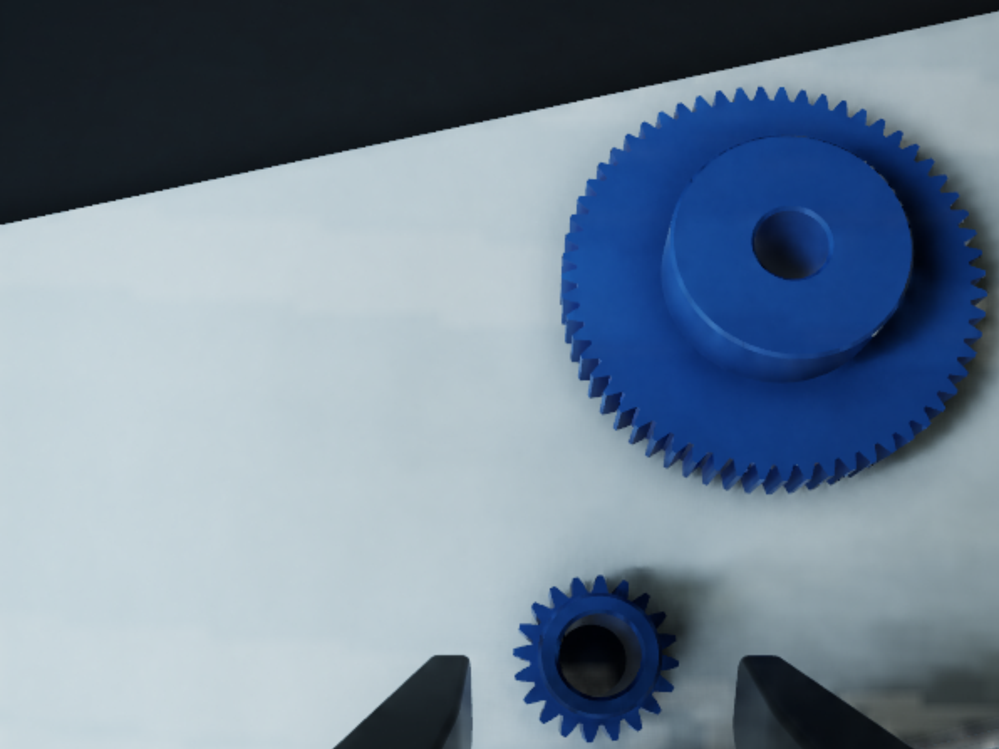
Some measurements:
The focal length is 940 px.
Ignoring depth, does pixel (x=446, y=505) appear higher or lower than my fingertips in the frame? higher
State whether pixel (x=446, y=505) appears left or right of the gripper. left
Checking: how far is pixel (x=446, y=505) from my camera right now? 14.2cm
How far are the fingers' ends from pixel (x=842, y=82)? 11.3cm
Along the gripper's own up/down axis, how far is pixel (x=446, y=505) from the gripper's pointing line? up: 0.6cm
